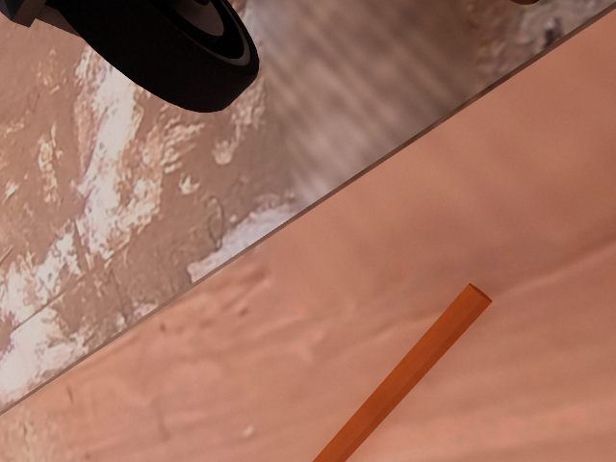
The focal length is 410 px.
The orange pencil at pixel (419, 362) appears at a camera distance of 16 cm.
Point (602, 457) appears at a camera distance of 14 cm.
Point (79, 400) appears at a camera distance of 30 cm.
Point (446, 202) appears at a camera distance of 17 cm.
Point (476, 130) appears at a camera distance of 16 cm.
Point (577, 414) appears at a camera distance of 14 cm.
